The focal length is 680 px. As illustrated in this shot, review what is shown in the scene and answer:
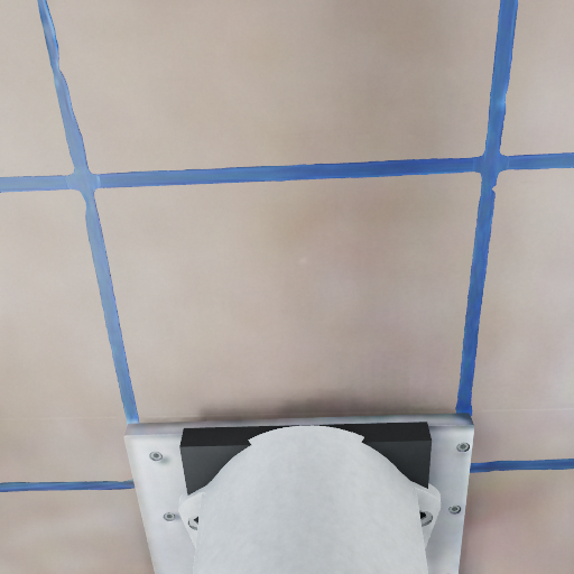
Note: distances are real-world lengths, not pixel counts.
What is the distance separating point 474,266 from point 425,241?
3.7 centimetres

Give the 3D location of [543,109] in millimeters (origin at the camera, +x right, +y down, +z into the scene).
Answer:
(143, -99, 376)

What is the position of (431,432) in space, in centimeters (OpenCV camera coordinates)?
(10.2, 10.2, 47.6)

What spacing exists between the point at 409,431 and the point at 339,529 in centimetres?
9.4

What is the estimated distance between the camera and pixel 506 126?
0.381 m

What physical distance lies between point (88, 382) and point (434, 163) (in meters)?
0.279

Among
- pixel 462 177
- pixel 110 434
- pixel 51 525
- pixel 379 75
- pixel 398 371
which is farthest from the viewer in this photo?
pixel 51 525

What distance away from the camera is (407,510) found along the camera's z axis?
17.53 inches

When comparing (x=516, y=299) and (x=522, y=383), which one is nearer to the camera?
(x=516, y=299)

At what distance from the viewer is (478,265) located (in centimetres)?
42.5

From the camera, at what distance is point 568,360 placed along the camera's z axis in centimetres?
46.1

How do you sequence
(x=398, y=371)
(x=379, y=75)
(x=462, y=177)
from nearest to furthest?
1. (x=379, y=75)
2. (x=462, y=177)
3. (x=398, y=371)

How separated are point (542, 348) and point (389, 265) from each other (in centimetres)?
12.4

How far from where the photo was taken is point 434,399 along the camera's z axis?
48.0cm

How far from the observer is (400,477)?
0.463 metres

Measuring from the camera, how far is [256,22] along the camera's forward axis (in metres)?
0.356

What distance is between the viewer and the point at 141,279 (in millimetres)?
434

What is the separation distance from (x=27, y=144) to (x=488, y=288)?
0.295 meters

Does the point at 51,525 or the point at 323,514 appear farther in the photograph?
the point at 51,525

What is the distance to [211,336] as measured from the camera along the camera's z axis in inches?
17.93

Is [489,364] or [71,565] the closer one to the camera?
[489,364]

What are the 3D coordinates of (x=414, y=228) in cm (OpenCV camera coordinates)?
(7.8, -3.6, 41.3)

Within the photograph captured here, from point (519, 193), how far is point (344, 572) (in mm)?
241
